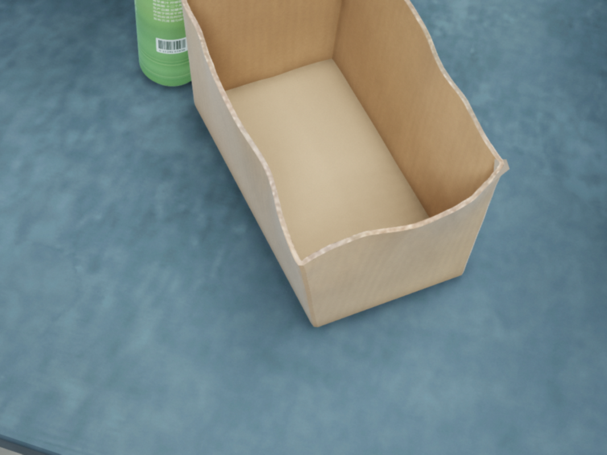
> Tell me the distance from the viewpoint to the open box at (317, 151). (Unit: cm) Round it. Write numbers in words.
Ninety-nine centimetres
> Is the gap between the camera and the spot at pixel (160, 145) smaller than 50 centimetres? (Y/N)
N
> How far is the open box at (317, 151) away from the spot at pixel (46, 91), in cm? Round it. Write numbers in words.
Twenty-three centimetres
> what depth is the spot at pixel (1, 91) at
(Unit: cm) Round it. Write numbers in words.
One hundred one centimetres
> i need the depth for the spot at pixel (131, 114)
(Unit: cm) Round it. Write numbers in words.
One hundred centimetres
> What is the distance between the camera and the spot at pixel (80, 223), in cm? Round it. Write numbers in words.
Ninety-five centimetres
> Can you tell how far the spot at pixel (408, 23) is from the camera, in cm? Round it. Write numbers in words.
Eighty-nine centimetres
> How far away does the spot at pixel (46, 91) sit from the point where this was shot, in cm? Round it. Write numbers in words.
One hundred one centimetres
